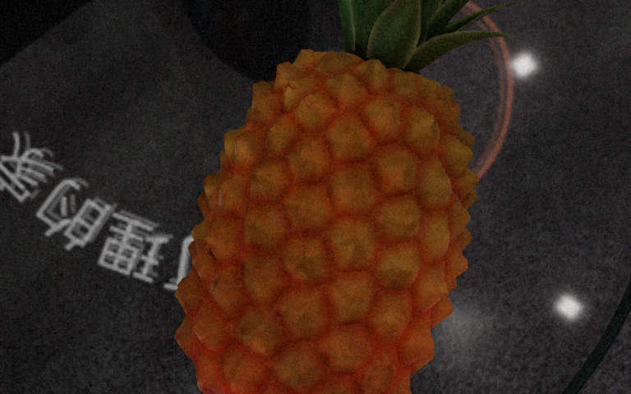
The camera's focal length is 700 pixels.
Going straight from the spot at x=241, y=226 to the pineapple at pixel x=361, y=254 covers 0.041 m.
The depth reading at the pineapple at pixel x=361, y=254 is 0.211 m.
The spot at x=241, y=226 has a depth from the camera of 0.225 m.
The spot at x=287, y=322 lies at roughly 0.216 m from the camera.
